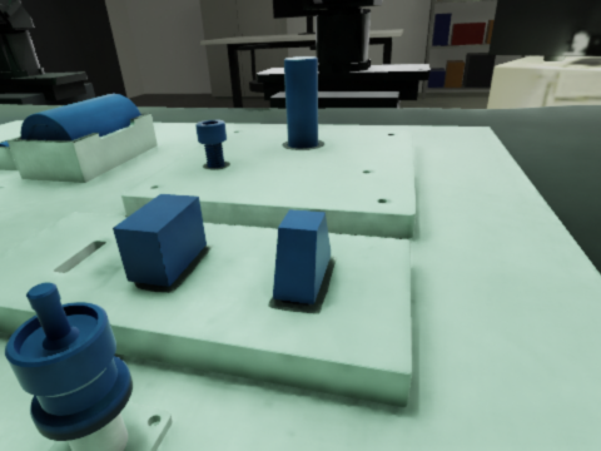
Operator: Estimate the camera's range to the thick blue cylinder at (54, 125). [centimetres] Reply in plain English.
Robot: I'd say 18.3 cm.
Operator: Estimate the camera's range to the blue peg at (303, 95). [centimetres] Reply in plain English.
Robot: I'd say 18.6 cm.
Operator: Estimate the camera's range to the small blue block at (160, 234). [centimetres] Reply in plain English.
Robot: I'd say 8.9 cm.
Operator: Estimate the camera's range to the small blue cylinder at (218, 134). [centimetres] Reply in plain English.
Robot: I'd say 16.7 cm.
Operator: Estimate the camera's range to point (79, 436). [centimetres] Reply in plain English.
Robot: I'd say 5.6 cm.
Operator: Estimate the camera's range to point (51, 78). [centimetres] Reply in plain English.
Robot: I'd say 54.1 cm.
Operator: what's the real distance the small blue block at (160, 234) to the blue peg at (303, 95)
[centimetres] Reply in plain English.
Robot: About 12.1 cm.
